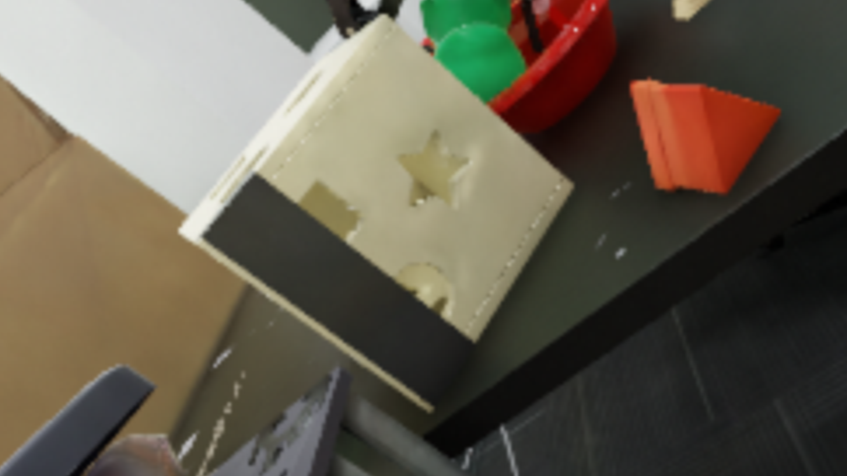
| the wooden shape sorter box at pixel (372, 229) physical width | 0.159 meters |
